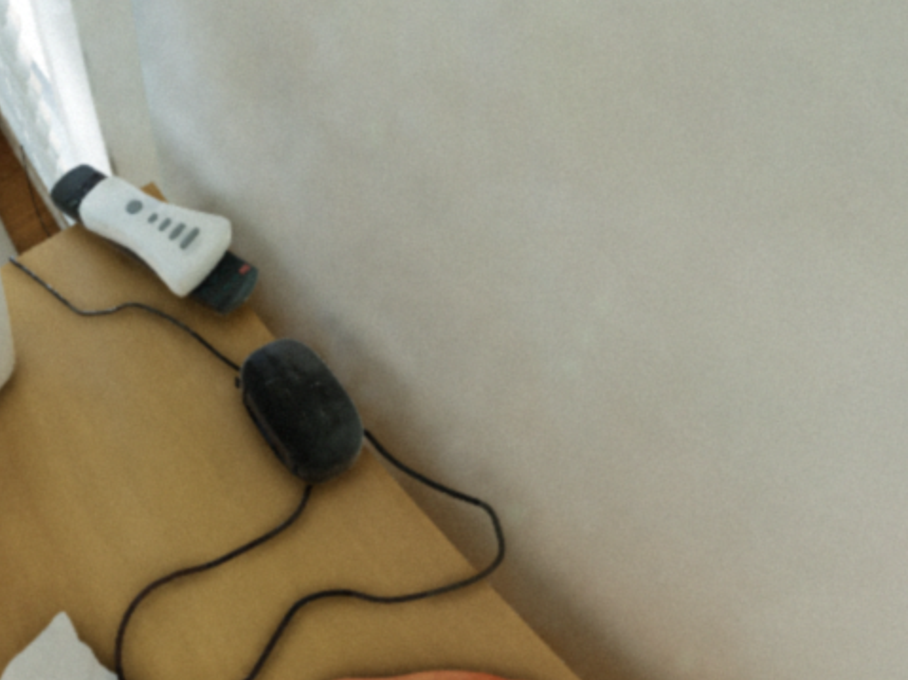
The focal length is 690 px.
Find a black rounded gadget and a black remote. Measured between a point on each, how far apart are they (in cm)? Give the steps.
Black rounded gadget: at (315, 432), depth ≈ 44.4 cm
Black remote: at (226, 281), depth ≈ 51.2 cm
Gap in the image plane ≈ 13.3 cm
Depth gap = 51.2 − 44.4 = 6.8 cm
Total distance = √(gap in the image plane² + depth gap²) = √(13.3² + 6.8²) = 14.9 cm
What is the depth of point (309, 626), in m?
0.415
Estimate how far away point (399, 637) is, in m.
0.421
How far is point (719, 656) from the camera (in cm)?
36.7
